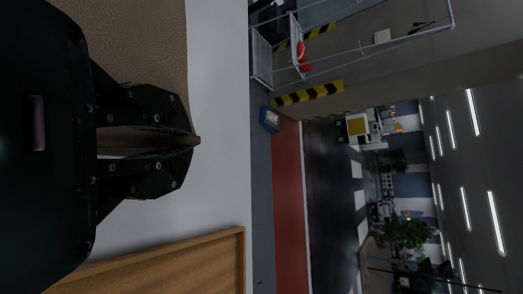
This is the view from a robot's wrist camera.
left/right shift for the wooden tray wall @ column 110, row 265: Left by 125 millimetres.
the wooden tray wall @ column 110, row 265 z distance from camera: 269 millimetres.
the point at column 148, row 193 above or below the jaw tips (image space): Below.
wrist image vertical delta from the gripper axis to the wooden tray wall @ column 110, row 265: Down by 159 millimetres.
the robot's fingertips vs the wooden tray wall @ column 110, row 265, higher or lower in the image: Higher.
